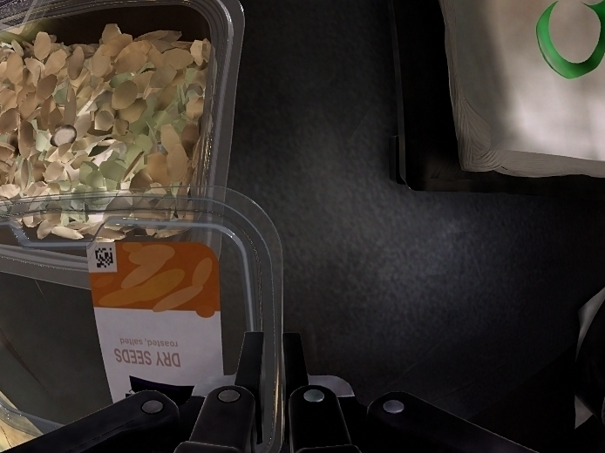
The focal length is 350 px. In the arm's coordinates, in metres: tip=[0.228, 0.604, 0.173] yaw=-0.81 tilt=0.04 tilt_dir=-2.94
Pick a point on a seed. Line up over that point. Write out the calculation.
Seed: at (66, 130)
Going straight down, the gripper lands at: (277, 278)
Error right in the image ≈ -0.105 m
Error up in the image ≈ 0.090 m
Image right, in the arm's axes = (cos(yaw), sin(yaw)) = (cos(-0.81), sin(-0.81)) = (0.689, -0.724)
Image up, in the arm's axes = (-sin(yaw), cos(yaw)) = (0.724, 0.689)
Move = error right × image right + error up × image up = -0.105 × (0.689, -0.724) + 0.090 × (0.724, 0.689) = (-0.007, 0.138) m
New position = tip + move = (0.228, 0.604) + (-0.007, 0.138) = (0.221, 0.742) m
Length of the move = √((-0.007)² + 0.138²) = 0.138 m
Already lined up (within 0.02 m)? 0.138 ≥ 0.02, so no
